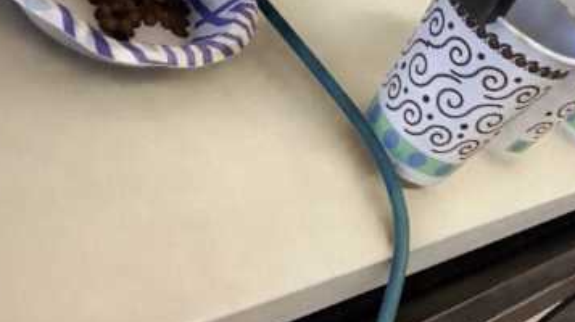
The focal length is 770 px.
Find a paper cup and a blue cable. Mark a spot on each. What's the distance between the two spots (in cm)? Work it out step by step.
Paper cup: at (471, 90), depth ≈ 38.4 cm
Blue cable: at (387, 308), depth ≈ 38.6 cm
Difference in the image plane ≈ 11.7 cm
Depth difference = 38.6 − 38.4 = 0.2 cm
Total distance = √(difference in the image plane² + depth difference²) = √(11.7² + 0.2²) = 11.7 cm
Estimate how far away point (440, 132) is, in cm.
40.4
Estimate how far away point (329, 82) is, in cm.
43.8
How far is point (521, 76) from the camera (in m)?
0.374
